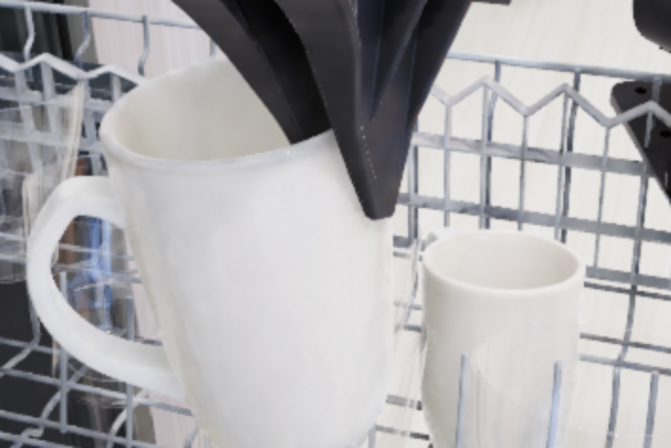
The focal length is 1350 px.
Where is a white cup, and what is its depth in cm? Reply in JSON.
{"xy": [250, 295], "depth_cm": 37.0}
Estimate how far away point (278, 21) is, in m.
0.348
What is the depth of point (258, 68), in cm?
34.8
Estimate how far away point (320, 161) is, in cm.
35.9
